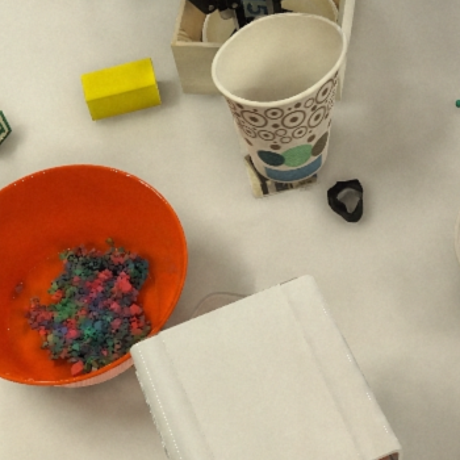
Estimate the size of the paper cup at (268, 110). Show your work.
Physical size: about 12.5 cm
Opposite edges: (257, 170), (287, 13)
Size in pixels = sqrt((287 - 257)^2 + (170 - 13)^2) = 160 px
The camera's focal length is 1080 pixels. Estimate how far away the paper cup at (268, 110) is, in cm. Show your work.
Distance = focal length * physical size / size in pixels = 1080 * 12.5 / 160 = 84.4 cm
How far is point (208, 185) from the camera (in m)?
0.85
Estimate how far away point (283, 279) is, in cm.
79.5
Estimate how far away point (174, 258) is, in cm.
76.0
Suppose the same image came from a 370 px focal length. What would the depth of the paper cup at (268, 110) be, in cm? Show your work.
Distance = focal length * physical size / size in pixels = 370 * 12.5 / 160 = 28.9 cm
